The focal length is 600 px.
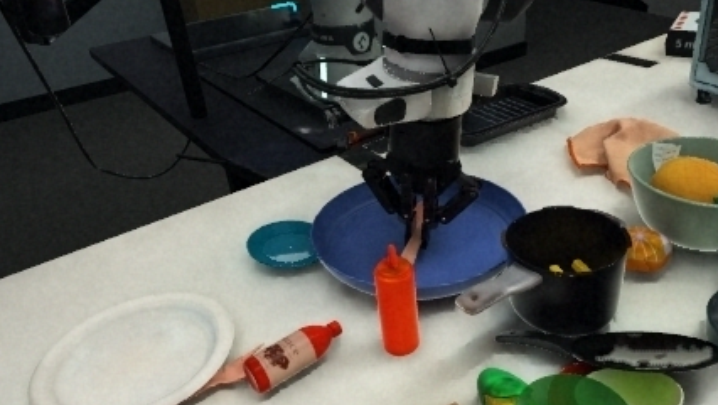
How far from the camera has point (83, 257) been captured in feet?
2.534

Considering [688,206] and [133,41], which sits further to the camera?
[133,41]

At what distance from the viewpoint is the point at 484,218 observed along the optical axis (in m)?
0.733

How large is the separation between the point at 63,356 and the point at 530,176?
59.8 cm

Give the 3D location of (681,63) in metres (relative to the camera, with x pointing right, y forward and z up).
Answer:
(0.659, 1.167, 0.284)

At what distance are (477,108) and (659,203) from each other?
49.9 centimetres

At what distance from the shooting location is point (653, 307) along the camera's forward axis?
566 millimetres

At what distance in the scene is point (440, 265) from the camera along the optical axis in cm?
65.9

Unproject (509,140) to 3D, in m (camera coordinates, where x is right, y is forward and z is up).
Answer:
(0.241, 0.933, 0.098)

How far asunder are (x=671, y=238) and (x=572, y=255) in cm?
11.4

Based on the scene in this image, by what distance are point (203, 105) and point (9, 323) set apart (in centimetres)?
67.6

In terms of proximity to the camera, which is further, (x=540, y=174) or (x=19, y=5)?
(x=540, y=174)

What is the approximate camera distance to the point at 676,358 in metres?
0.458

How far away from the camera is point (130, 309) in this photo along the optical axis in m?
0.644

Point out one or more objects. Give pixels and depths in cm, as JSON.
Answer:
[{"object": "white plate", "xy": [152, 358], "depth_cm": 59.2}, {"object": "small teal dish", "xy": [280, 243], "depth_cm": 72.9}, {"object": "red sauce bottle", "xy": [395, 284], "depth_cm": 51.0}]

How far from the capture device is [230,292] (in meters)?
0.673

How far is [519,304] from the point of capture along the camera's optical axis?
1.827 feet

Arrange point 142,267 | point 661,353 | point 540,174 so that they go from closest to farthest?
point 661,353 < point 142,267 < point 540,174
